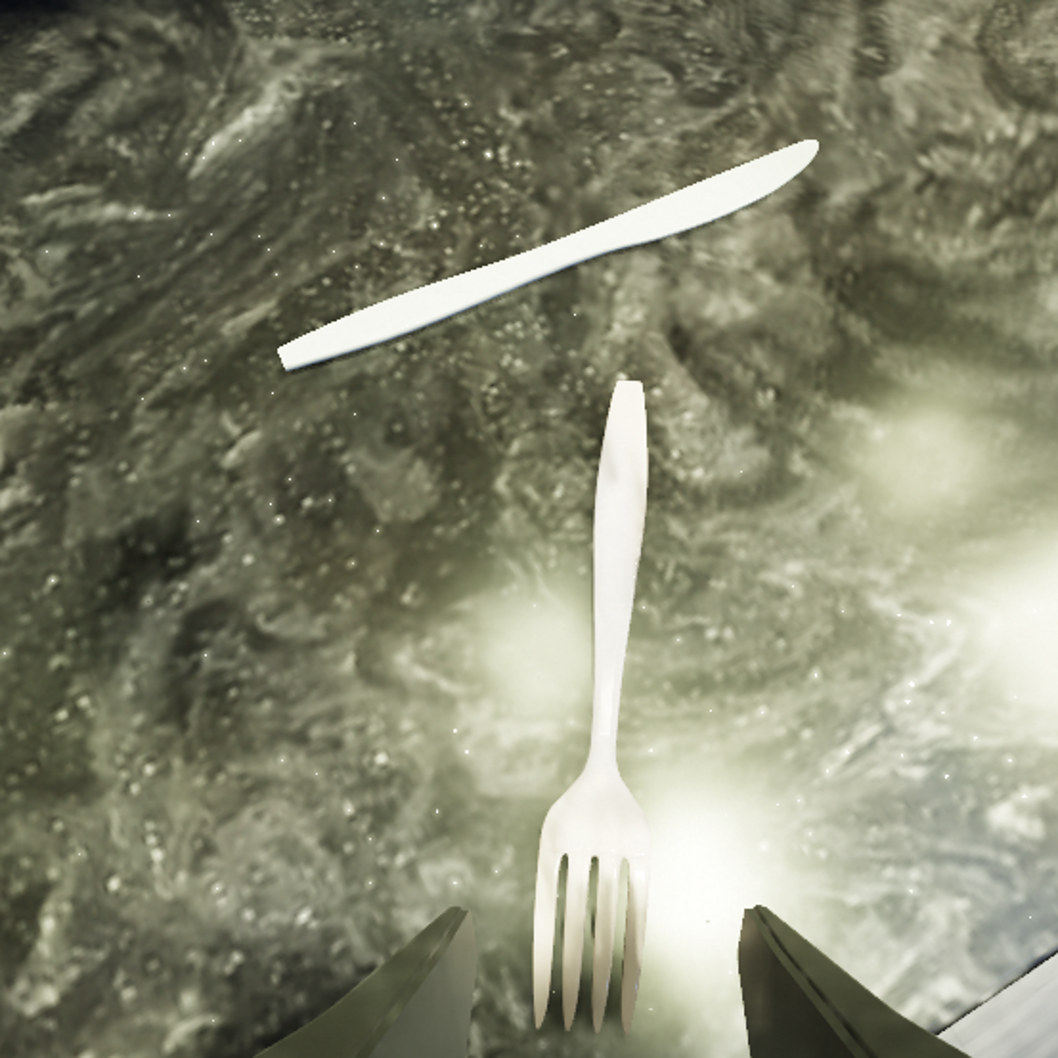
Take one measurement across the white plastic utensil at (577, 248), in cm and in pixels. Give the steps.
Physical size: about 18.3 cm
Endpoints: (283, 362), (810, 160)
Size in pixels = sqrt((810 - 283)^2 + (362 - 160)^2) = 564 px
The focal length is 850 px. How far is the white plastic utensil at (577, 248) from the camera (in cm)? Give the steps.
Depth = focal length * physical size / size in pixels = 850 * 18.3 / 564 = 27.6 cm
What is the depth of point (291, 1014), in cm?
20.0
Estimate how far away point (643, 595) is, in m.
0.236
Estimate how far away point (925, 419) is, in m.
0.255
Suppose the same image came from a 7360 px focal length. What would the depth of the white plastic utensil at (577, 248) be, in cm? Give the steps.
Depth = focal length * physical size / size in pixels = 7360 * 18.3 / 564 = 238.8 cm
